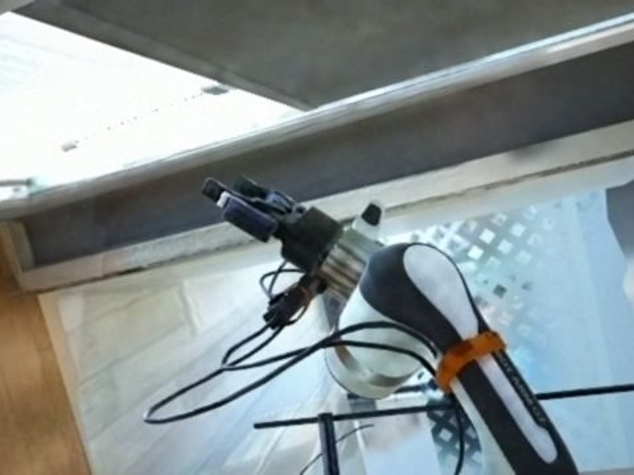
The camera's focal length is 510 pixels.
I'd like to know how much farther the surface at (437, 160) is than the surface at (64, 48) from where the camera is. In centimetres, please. 79.9
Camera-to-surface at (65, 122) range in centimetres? 68.5
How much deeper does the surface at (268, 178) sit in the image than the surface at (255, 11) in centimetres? 94.8
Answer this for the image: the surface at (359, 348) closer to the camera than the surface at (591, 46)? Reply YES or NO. YES
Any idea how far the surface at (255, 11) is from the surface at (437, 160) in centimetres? 89.7
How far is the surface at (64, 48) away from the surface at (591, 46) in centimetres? 101.2
